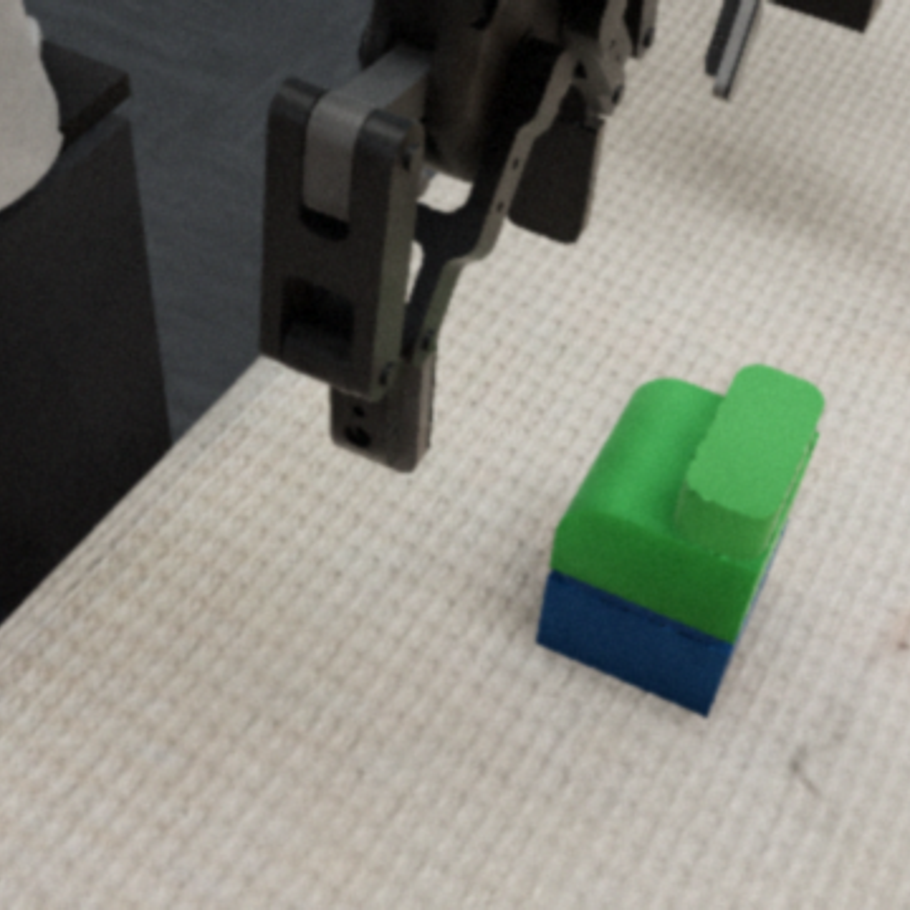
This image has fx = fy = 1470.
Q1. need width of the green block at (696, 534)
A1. approximately 6.3 cm

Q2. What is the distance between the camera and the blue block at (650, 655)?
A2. approximately 47.3 cm

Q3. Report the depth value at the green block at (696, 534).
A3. approximately 42.5 cm

